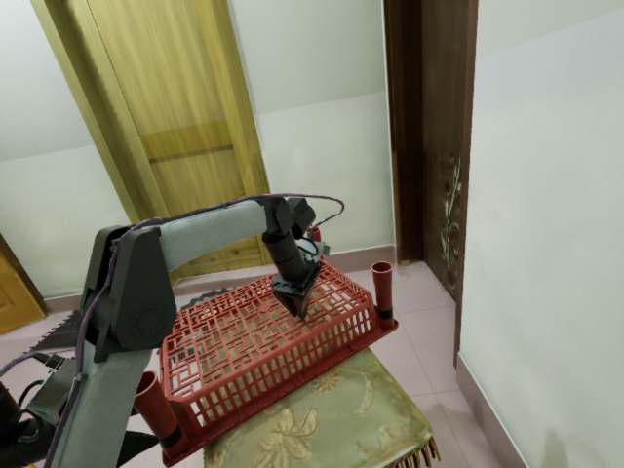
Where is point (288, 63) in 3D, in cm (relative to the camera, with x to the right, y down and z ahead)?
(-12.2, -87.0, 141.7)

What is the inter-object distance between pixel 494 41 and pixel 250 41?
1.195 m

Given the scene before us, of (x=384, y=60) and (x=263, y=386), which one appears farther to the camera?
(x=384, y=60)

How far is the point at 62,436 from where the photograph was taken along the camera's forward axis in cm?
27.7

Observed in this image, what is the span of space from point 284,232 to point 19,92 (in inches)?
74.91

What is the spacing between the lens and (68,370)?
0.365 m

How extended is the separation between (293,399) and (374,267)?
0.308 m

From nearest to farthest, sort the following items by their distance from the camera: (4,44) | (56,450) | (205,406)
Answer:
1. (56,450)
2. (205,406)
3. (4,44)

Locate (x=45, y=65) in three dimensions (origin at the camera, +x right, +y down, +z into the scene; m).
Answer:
(-1.344, -0.848, 1.397)

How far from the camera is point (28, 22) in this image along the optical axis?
1.328 m

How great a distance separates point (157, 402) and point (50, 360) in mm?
153

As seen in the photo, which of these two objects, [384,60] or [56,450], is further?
[384,60]

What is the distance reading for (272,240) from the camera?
51.1cm

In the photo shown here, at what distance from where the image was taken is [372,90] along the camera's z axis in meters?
1.473

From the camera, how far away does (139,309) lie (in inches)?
11.24

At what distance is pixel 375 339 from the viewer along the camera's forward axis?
616mm

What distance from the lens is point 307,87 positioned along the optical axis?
146.0 centimetres
